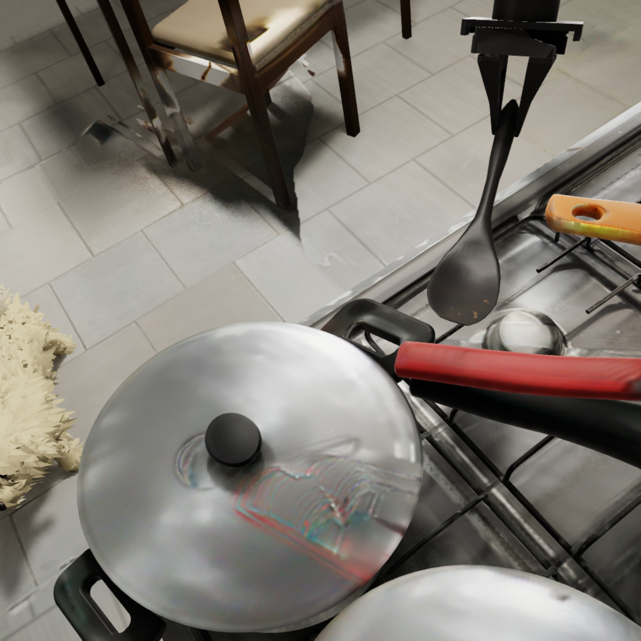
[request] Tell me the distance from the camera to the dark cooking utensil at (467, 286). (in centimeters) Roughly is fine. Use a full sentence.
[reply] From the lens, the dark cooking utensil at (467, 286) is about 51 centimetres away.
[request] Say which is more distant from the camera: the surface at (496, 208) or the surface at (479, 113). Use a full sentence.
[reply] From the camera's viewpoint, the farther of the surface at (496, 208) and the surface at (479, 113) is the surface at (479, 113).
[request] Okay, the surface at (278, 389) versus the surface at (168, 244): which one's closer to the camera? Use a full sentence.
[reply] Of the surface at (278, 389) and the surface at (168, 244), the shallower in depth is the surface at (278, 389).
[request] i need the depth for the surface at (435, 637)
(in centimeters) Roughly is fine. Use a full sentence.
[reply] The z-distance from the camera to the surface at (435, 637) is 30 centimetres.
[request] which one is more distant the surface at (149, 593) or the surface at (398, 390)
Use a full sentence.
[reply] Measured from the camera, the farther of the surface at (149, 593) and the surface at (398, 390) is the surface at (398, 390).
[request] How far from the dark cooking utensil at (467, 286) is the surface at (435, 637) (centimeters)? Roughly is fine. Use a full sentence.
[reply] The Euclidean distance from the surface at (435, 637) to the dark cooking utensil at (467, 286) measures 28 centimetres.
